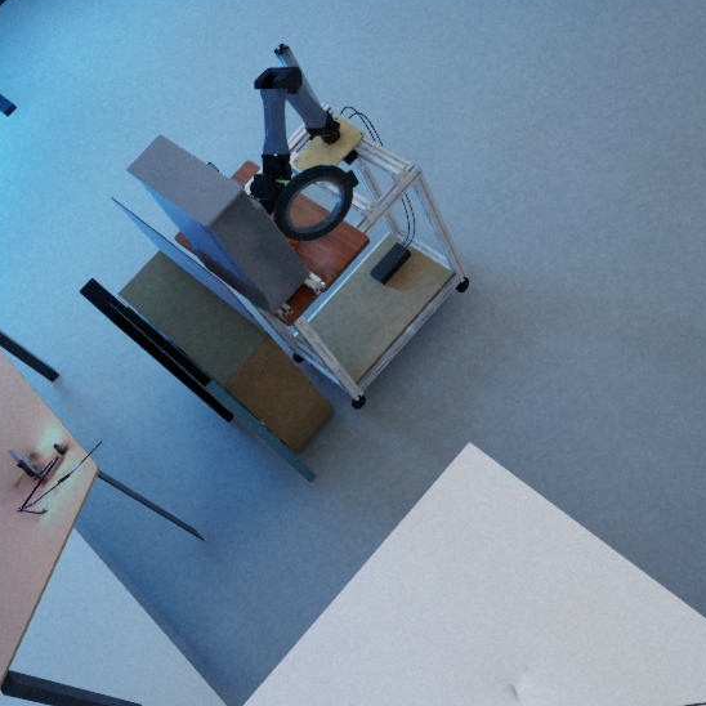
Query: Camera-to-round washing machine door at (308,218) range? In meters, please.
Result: 2.69
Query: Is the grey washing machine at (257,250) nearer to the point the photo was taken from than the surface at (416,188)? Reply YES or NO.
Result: YES.
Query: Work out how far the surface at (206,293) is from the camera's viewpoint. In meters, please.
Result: 3.15
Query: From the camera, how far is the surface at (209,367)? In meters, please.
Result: 3.00
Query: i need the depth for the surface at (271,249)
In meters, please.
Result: 2.61
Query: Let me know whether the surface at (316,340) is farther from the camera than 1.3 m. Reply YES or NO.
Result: YES.
